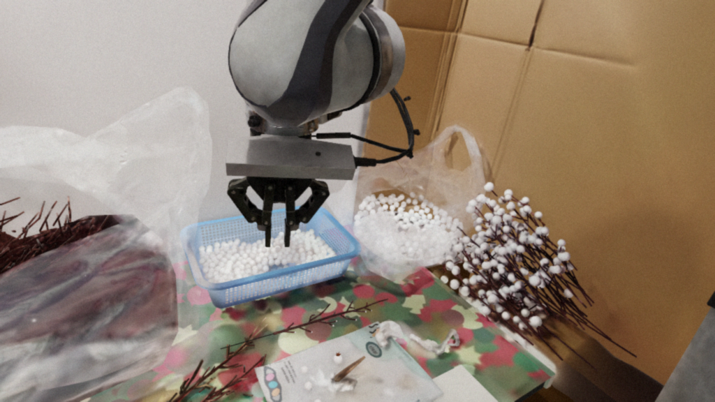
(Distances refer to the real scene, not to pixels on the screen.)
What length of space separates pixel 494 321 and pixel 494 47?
0.509 m

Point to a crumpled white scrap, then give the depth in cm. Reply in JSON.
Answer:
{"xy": [392, 331], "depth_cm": 59.6}

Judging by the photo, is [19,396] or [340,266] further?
[340,266]

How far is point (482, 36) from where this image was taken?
776 mm

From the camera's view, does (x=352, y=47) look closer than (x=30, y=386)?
Yes

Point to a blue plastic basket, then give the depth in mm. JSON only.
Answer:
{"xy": [220, 291], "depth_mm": 585}

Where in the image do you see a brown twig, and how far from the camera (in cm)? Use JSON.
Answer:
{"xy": [285, 330], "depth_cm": 57.5}

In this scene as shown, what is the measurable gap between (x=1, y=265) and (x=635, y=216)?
88.4cm

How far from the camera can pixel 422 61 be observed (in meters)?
0.819

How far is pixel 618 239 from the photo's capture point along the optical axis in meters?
0.656

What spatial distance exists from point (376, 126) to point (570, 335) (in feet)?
1.693

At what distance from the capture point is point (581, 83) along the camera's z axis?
2.168 ft

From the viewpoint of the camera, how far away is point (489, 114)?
795mm

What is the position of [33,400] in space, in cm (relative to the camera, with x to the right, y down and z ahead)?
(-32.1, 19.8, 39.4)

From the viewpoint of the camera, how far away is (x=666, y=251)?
0.610 meters

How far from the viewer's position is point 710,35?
533 mm

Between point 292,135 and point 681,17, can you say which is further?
point 681,17

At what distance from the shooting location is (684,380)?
27.3 cm

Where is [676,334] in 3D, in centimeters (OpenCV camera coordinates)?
(49.9, 20.9, 62.2)

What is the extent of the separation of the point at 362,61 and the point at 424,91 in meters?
0.547
